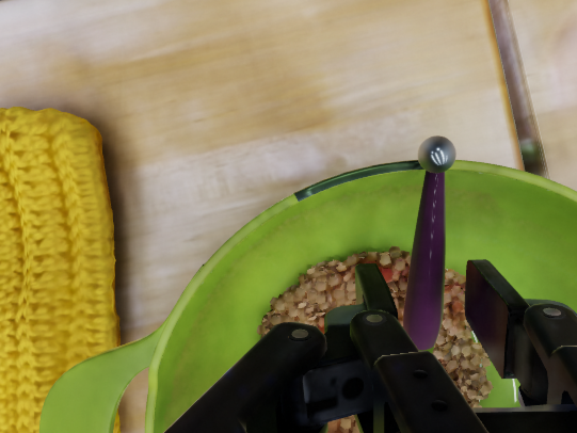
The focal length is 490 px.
The segment joining the spoon at (419, 295) and the loose lentils at (297, 311) has a length of seven centimetres.
The surface at (430, 59) is more remote from the camera than the spoon at (419, 295) by six centimetres.
The loose lentils at (297, 311) and the surface at (553, 370) differ in depth, and the closer of them is the surface at (553, 370).
The segment joining the surface at (219, 39) and the surface at (430, 59) has a length of ten centimetres.
Weighing the surface at (37, 94) against the surface at (384, 285) for camera distance, the nearer is the surface at (384, 285).
